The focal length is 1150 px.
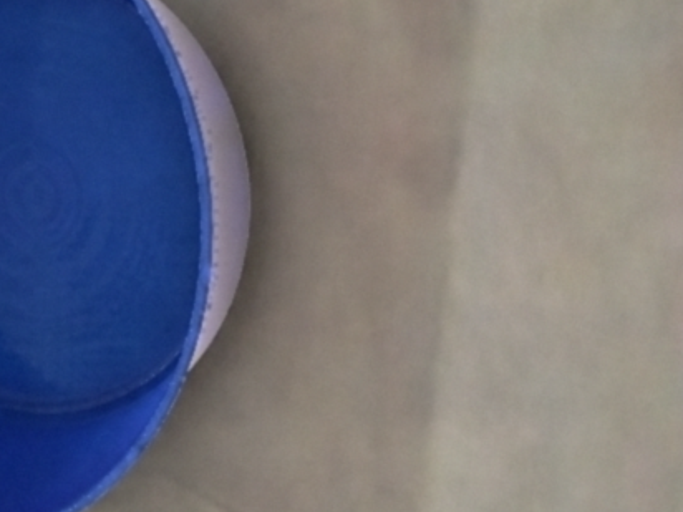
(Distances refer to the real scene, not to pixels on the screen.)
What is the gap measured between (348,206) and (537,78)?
1.64 inches

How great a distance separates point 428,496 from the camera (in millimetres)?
217

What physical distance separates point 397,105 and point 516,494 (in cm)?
7.5

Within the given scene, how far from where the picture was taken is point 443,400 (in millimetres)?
214

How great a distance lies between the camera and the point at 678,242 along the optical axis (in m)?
0.197

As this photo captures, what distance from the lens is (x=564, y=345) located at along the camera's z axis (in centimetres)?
20.5

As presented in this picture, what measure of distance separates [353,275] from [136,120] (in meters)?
0.052

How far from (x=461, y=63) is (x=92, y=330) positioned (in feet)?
0.298

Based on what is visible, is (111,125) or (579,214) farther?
(111,125)

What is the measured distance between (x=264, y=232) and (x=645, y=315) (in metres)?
0.073

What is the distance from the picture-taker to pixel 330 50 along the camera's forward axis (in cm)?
21.3

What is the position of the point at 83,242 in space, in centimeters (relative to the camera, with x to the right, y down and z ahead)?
(-5.1, -0.3, 23.0)

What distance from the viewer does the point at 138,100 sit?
0.731 ft

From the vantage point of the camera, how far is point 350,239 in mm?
216

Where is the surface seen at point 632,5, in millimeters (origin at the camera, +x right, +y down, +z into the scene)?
(49, -42, 195)

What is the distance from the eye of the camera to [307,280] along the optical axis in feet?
0.720

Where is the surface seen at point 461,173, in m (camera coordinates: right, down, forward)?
(0.022, -0.015, 0.208)

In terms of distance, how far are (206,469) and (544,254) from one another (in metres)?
0.081

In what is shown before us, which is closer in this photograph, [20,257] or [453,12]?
[453,12]

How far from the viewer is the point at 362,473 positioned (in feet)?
0.724
